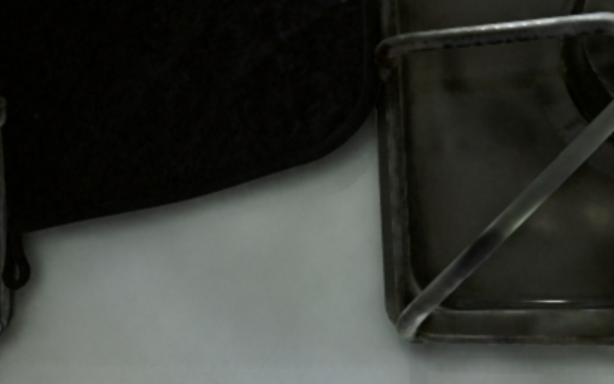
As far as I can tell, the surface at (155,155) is 0.365 meters from the camera.
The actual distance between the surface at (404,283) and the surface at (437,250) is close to 0.024 meters.
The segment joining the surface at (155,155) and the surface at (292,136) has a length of 0.060 meters.
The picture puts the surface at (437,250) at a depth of 0.361 meters.
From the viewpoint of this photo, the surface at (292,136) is 0.349 meters away.
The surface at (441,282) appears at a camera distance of 0.305 meters.
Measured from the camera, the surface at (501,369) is 0.336 meters away.
